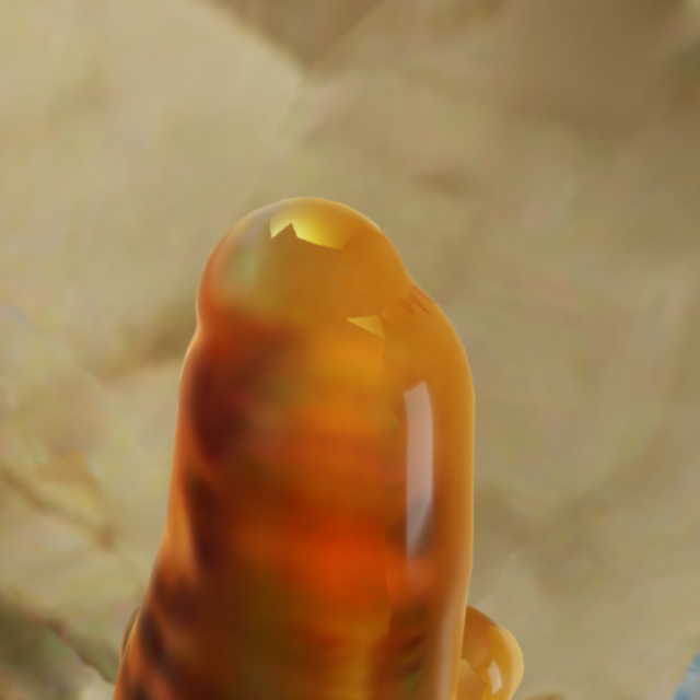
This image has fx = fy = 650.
Input: Please report the distance between the lens and the orange striped toy tiger @ (319, 398). Give it in inches. Digits only.
Output: 1.6
Input: Along the viewing direction, how far away is the surface at (304, 288)? Give it in inches. Digits only.
Output: 1.7
Input: How far is the surface at (155, 618) from me, looking through this camera? Give it in inches. Digits only.
Output: 1.9
Input: is the camera less than 1 in away from the surface at (278, 293)
(Y/N)
Output: N
